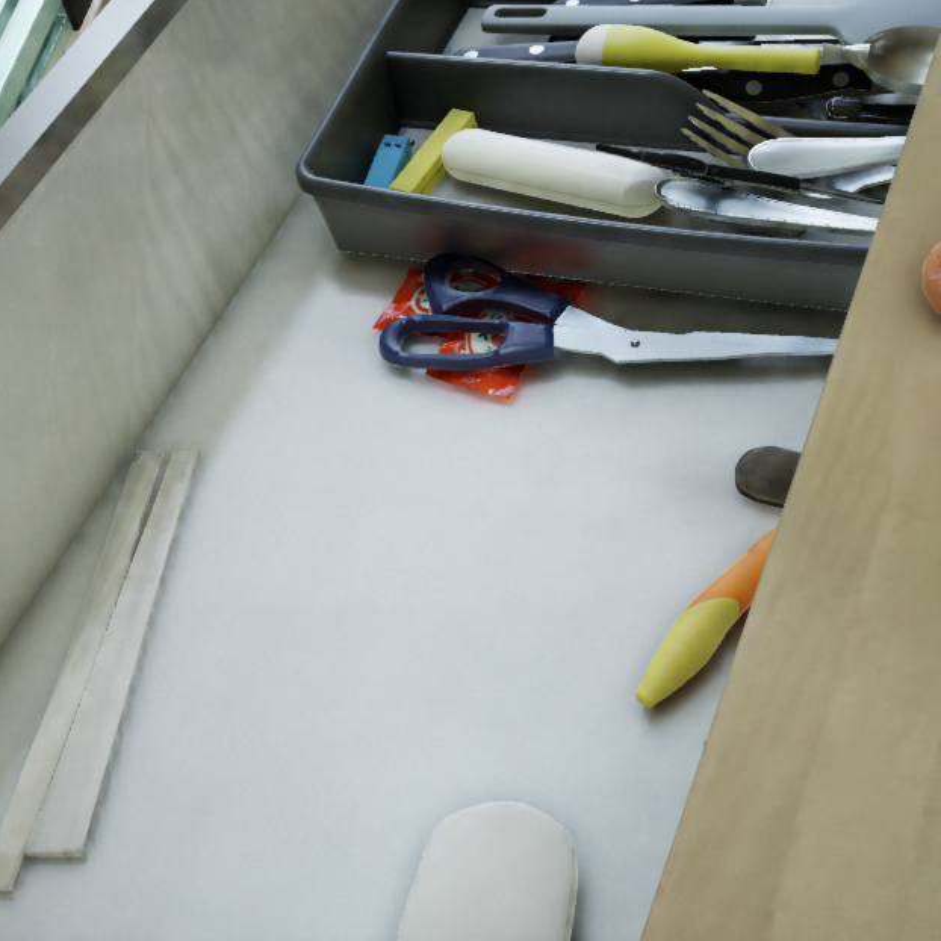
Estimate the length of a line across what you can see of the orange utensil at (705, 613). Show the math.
Actual span ≈ 1.6 cm
Edges: (691, 602), (727, 630)
Span in the image = √((727 − 691)² + (630 − 602)²) = 46 px
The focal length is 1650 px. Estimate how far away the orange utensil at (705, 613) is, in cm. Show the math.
Distance = focal length × actual span / span in the image = 1650 × 1.6 / 46 = 57.4 cm
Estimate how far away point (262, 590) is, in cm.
64.8
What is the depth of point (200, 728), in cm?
60.8
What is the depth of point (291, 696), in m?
0.610
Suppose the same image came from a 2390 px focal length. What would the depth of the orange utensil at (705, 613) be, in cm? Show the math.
Distance = focal length × actual span / span in the image = 2390 × 1.6 / 46 = 83.1 cm
